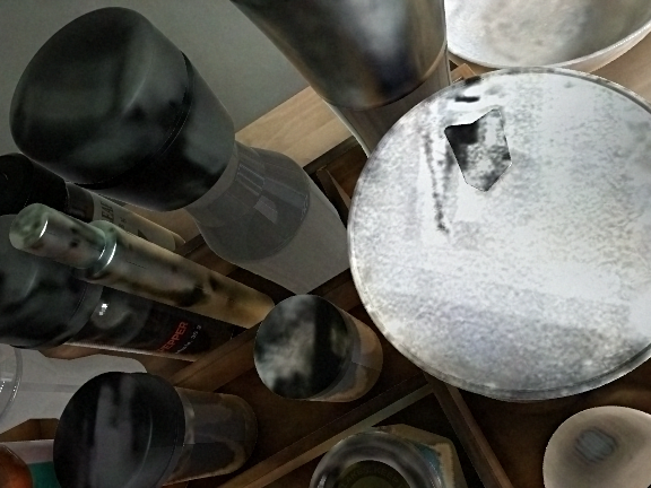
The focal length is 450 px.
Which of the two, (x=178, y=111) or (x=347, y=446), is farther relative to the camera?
(x=347, y=446)

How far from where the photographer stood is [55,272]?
0.18 meters

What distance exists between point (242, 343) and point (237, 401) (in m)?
0.04

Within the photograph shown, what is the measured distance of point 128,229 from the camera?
0.936ft

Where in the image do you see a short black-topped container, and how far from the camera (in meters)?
(182, 429), 0.197 meters

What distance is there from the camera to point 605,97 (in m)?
0.11

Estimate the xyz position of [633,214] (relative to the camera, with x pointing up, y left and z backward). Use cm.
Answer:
(0.7, -6.9, -9.7)

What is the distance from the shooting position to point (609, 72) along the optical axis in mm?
262

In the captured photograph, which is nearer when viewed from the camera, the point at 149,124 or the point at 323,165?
the point at 149,124

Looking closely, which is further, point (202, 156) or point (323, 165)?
point (323, 165)

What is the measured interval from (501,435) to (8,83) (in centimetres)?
32.5

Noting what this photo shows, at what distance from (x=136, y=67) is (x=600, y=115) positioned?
0.389ft

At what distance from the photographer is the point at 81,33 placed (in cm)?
13.6

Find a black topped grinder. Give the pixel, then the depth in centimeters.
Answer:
[112, 64], 12.5 centimeters

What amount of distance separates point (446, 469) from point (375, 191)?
0.12 m

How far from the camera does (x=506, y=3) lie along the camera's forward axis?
0.966 feet

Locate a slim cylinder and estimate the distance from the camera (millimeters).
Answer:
(156, 270), 195 millimeters

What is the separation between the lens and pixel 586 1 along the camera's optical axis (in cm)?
27.3

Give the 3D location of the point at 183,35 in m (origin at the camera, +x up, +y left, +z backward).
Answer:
(0.127, 0.086, -0.285)

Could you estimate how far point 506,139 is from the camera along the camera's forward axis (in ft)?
0.38
